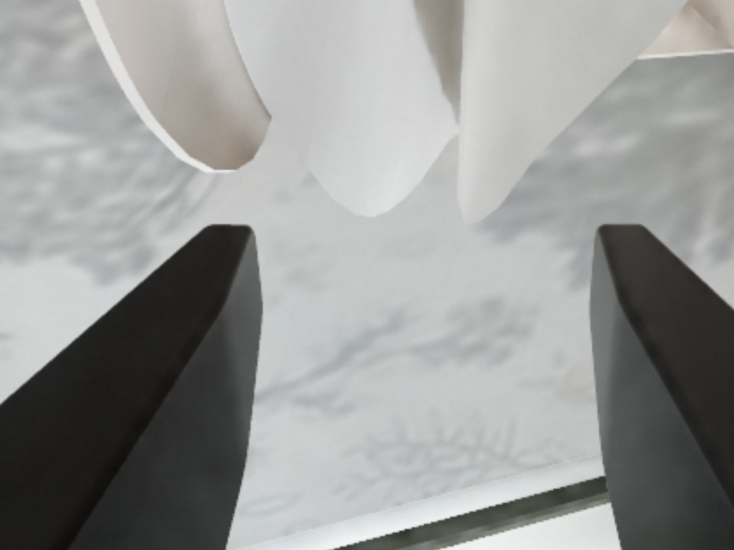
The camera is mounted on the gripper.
Point (338, 435) sits 22cm from the camera.
Point (435, 48) sits 14cm from the camera.
Point (6, 522) sits 7cm from the camera.
Point (614, 540) sits 26cm from the camera.
Point (377, 105) sits 10cm from the camera.
Point (666, 505) sits 8cm from the camera.
